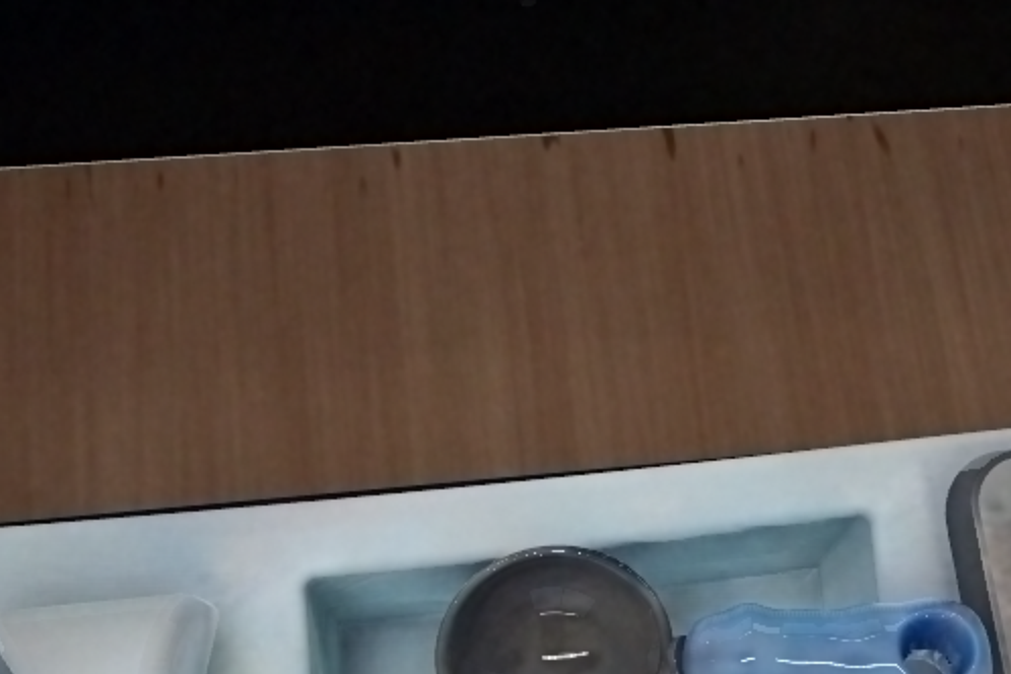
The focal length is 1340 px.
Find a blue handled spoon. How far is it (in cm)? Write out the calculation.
Pixel: (522, 628)
Opposite edges: (434, 656), (990, 656)
Apparent span = 990 − 434 = 556 px
Physical span ≈ 8.6 cm
Depth = focal length × physical span ÷ apparent span = 1340 × 8.6 ÷ 556 = 20.7 cm
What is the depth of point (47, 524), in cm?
21.4
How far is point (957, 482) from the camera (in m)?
0.228
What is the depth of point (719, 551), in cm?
23.6
